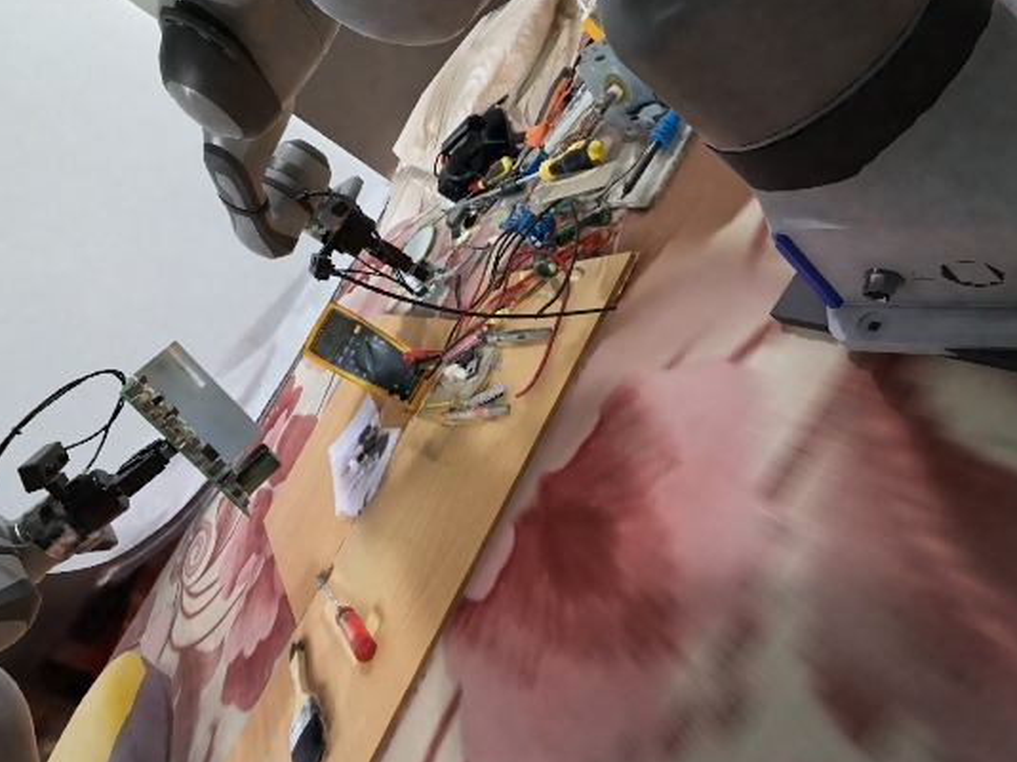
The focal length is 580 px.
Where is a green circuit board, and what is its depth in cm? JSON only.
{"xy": [195, 402], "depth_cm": 86.5}
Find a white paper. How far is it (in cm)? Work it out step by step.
Location: (351, 481)
Endpoints: (335, 509), (377, 411)
Span in the image = √((377 - 335)² + (509 - 411)²) = 107 px
Physical span ≈ 16.8 cm
Depth = focal length · physical span / span in the image = 580 · 16.8 / 107 = 91.1 cm
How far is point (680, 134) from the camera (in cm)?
60.6
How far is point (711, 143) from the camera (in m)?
0.305
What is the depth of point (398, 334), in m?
1.083
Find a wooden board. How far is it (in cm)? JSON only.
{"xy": [465, 479], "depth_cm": 62.6}
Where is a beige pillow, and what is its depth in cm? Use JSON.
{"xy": [513, 37], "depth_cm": 103.5}
